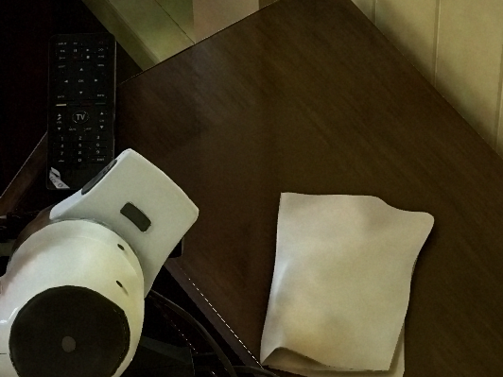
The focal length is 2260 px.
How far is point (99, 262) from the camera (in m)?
1.345
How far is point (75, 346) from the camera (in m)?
1.311
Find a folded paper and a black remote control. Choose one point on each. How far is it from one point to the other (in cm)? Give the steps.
Folded paper: pixel (319, 260), depth ≈ 172.8 cm
Black remote control: pixel (88, 133), depth ≈ 177.2 cm
Difference in the image plane ≈ 20.6 cm
Depth difference = 177.2 - 172.8 = 4.4 cm
Straight-line distance = sqrt(difference in the image plane^2 + depth difference^2) = sqrt(20.6^2 + 4.4^2) = 21.1 cm
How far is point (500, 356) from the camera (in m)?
1.682
